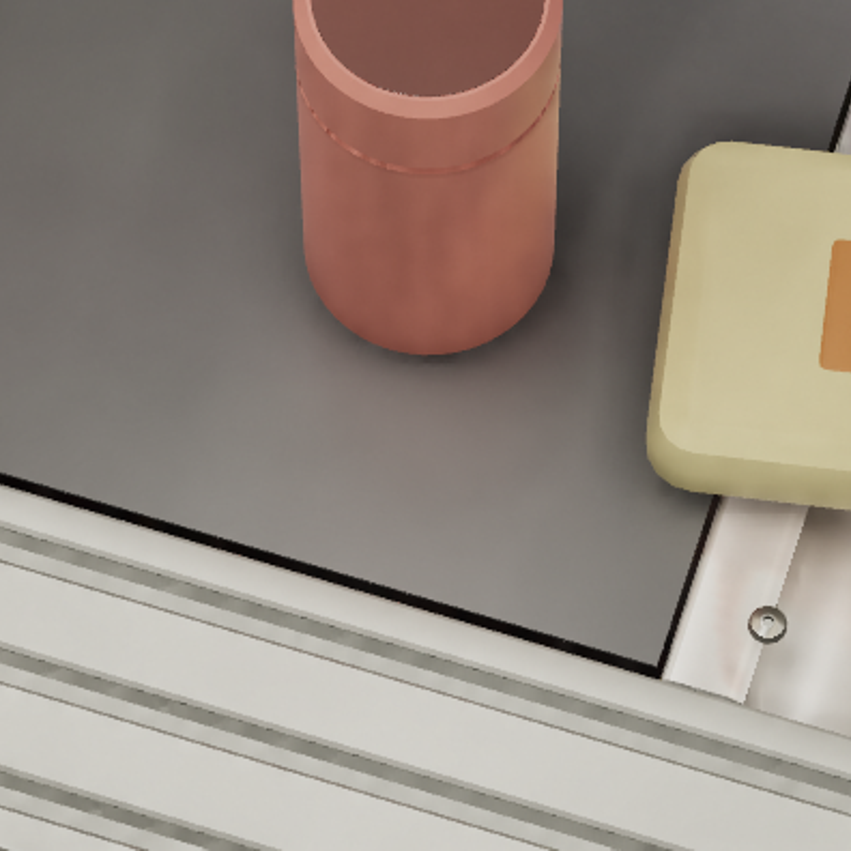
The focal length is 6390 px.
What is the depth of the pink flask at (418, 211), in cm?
154.1
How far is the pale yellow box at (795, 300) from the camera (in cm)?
162.9
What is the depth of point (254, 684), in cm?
153.5
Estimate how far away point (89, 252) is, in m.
1.587
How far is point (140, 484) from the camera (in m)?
1.559
